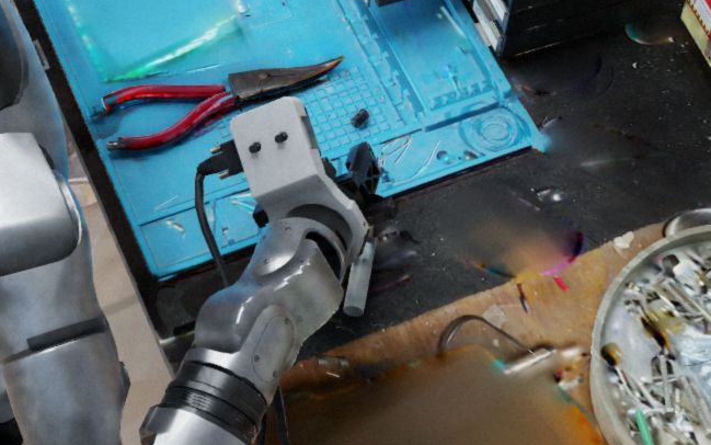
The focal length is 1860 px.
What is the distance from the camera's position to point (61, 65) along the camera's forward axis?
1.41m

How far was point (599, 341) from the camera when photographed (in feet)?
4.08

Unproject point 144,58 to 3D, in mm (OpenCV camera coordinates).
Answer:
(-161, -124, 1418)

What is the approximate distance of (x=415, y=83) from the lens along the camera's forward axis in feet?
4.63

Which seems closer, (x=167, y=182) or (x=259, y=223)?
(x=259, y=223)

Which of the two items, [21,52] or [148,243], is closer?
[21,52]

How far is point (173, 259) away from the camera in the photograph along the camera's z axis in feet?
4.35

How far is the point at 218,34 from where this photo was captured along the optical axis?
4.698ft

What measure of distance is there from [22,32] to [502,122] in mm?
388

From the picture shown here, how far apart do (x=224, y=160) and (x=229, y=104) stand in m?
0.15

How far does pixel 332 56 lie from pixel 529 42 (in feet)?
0.49

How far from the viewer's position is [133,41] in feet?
4.68

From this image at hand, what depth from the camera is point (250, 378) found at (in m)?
1.12

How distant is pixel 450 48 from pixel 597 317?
0.28 metres

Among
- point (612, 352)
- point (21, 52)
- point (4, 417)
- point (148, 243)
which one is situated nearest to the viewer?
point (21, 52)

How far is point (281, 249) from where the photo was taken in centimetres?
116.8

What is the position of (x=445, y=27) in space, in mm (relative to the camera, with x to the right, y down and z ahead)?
(69, -150, 1441)
